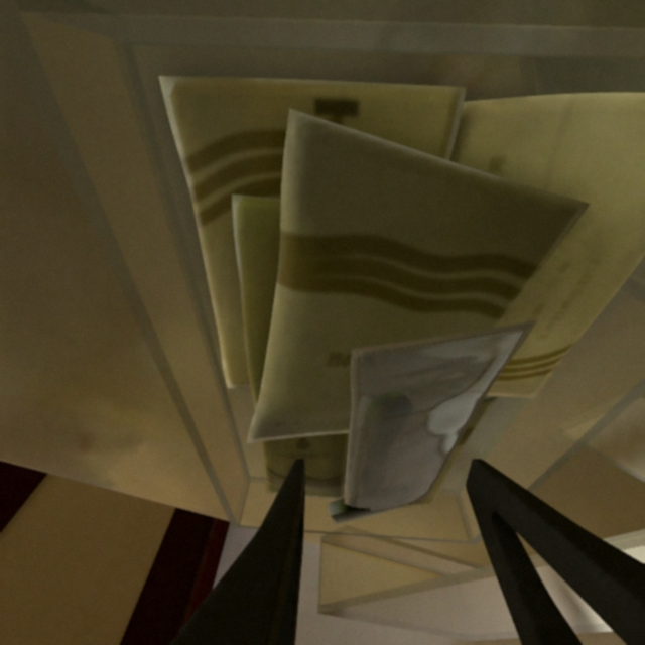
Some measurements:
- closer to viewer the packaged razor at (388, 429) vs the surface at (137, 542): the packaged razor at (388, 429)
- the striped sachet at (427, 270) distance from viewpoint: 6.8 centimetres
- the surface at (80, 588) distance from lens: 79.1 centimetres
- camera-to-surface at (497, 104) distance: 6.7 centimetres
